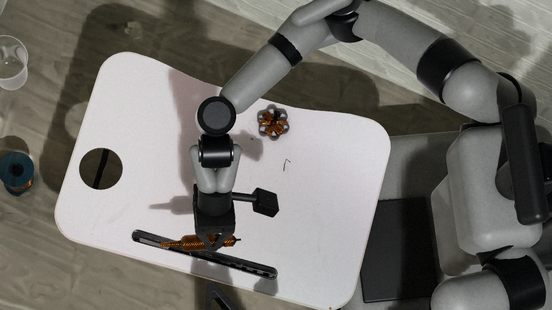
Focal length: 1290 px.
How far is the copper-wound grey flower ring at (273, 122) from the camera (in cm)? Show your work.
True span ≈ 6.7 cm
Edge pixels: (258, 132), (287, 114)
Span in pixels = √((287 - 258)² + (132 - 114)²) = 34 px
Depth = focal length · true span / span in pixels = 1290 · 6.7 / 34 = 254.2 cm
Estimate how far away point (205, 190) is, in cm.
214.6
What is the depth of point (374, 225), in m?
2.534
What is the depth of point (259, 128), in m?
2.485
